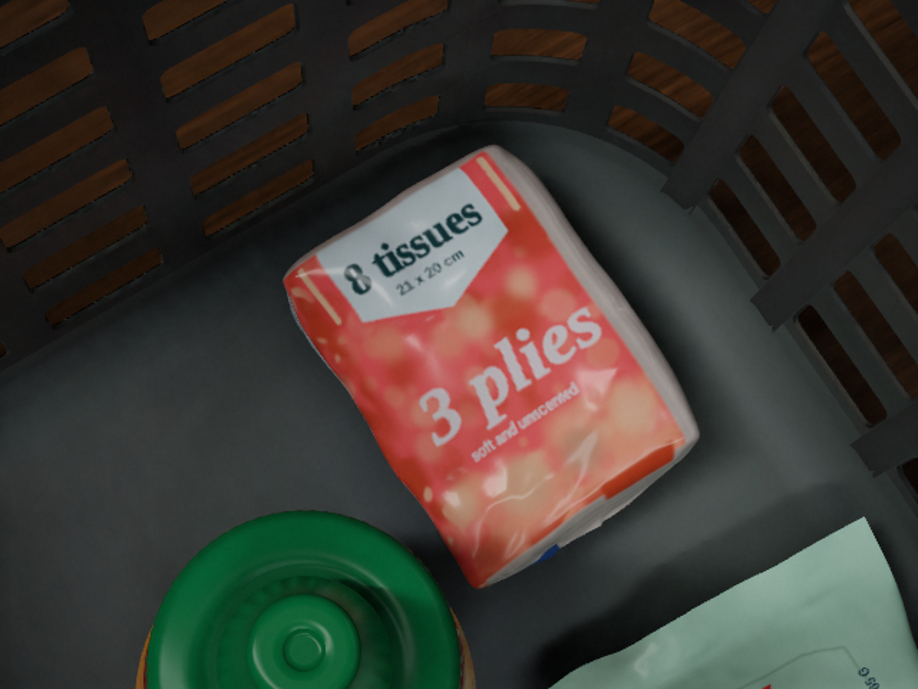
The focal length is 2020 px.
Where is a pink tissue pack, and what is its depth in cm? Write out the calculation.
Position in the image: (544, 447)
Edge pixels: (389, 200), (601, 523)
Size in the image = √((601 − 389)² + (523 − 200)²) = 386 px
Physical size ≈ 7.7 cm
Distance from the camera = focal length × physical size / size in the image = 2020 × 7.7 / 386 = 40.3 cm
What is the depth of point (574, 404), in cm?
39.7
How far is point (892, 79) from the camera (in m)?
0.33
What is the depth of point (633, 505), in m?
0.42
